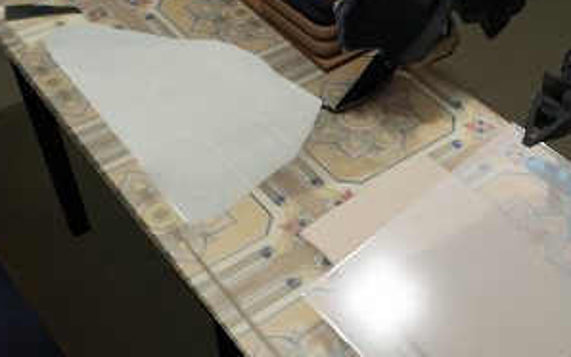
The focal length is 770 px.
Q: Estimate the distance that separates the translucent plastic bag @ [142, 85] and the clear plastic bag @ [493, 288]. Use centimeters.
A: approximately 68.4 cm
Q: Tell me the distance from the viewpoint to the translucent plastic bag @ [142, 85]. Use centimeters.
A: approximately 133.2 cm
Q: Not the pixel distance, the real one: how far is pixel [380, 29] from pixel [420, 22], in centimeters?
A: approximately 6.3 cm
Q: Who's closer to the camera, pixel [432, 181] or the clear plastic bag @ [493, 288]?
A: the clear plastic bag @ [493, 288]
Q: If you measured straight from pixel [343, 225] to pixel [543, 96] with a ruler, what would you get, in centimeters?
A: approximately 35.4 cm
Q: Say the depth of pixel [420, 22]. Use centimeters.
A: approximately 115.1 cm
Q: Depth of pixel [380, 29] from the viewer, in centimeters?
A: approximately 115.2 cm
